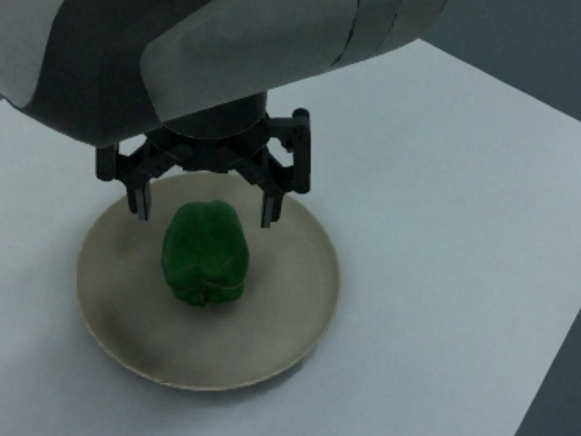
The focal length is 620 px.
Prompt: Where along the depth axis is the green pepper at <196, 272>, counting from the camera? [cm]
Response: Approx. 48.5 centimeters.

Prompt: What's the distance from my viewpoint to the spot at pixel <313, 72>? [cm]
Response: Approx. 23.3 centimeters.

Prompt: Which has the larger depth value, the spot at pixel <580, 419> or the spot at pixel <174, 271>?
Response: The spot at pixel <580, 419>.

